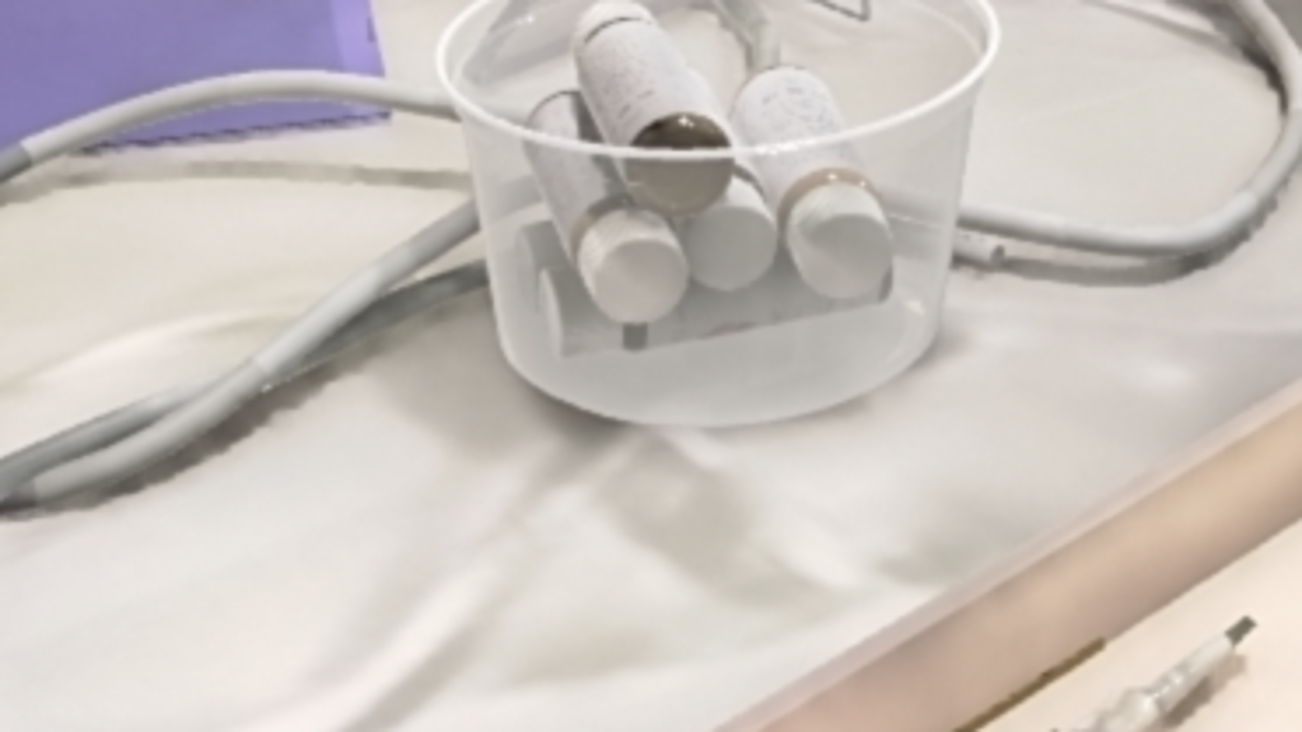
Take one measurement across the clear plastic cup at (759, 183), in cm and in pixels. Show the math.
Real size: about 10.5 cm
Endpoints: (473, 183), (962, 183)
Size in pixels = 962 - 473 = 489 px
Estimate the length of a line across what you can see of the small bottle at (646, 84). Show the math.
Real size: about 2.4 cm
Endpoints: (591, 116), (685, 63)
Size in pixels = sqrt((685 - 591)^2 + (116 - 63)^2) = 108 px
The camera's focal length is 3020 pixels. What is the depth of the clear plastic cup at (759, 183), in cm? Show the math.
Depth = focal length * real size / size in pixels = 3020 * 10.5 / 489 = 64.8 cm
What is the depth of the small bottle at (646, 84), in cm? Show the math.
Depth = focal length * real size / size in pixels = 3020 * 2.4 / 108 = 67.1 cm
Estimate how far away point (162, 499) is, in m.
0.632
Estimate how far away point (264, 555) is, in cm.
61.0
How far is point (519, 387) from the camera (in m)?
0.670
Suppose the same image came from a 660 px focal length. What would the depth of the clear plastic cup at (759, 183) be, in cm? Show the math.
Depth = focal length * real size / size in pixels = 660 * 10.5 / 489 = 14.2 cm
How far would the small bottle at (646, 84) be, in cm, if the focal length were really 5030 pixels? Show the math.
Depth = focal length * real size / size in pixels = 5030 * 2.4 / 108 = 111.8 cm
